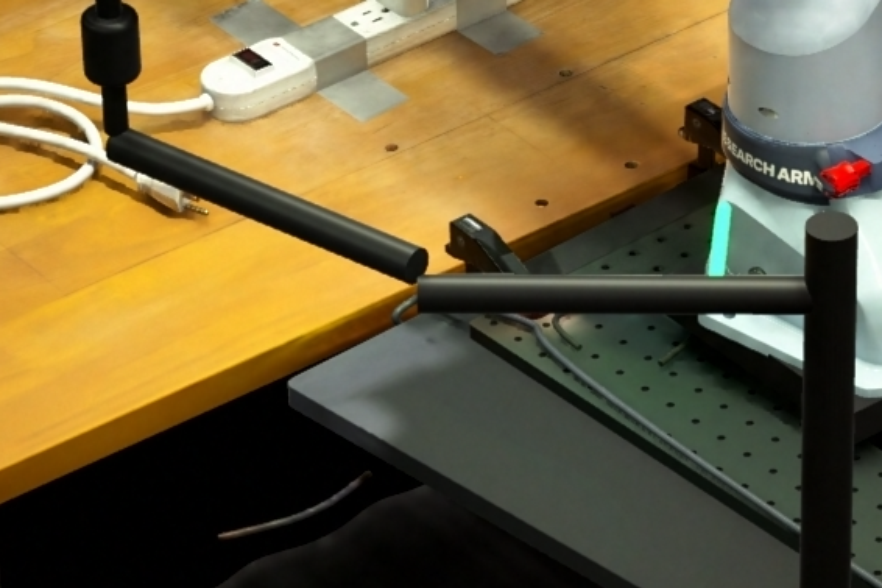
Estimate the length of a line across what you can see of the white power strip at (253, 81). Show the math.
True span ≈ 8.5 cm
Endpoints: (207, 101), (310, 58)
Apparent span = √((310 - 207)² + (101 - 58)²) = 112 px
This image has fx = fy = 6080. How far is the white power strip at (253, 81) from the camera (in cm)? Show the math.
Distance = focal length · true span / apparent span = 6080 · 8.5 / 112 = 461.4 cm
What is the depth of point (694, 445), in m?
4.037
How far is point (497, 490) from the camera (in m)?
4.022
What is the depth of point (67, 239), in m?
4.309
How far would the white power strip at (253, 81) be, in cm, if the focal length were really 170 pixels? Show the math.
Distance = focal length · true span / apparent span = 170 · 8.5 / 112 = 12.9 cm
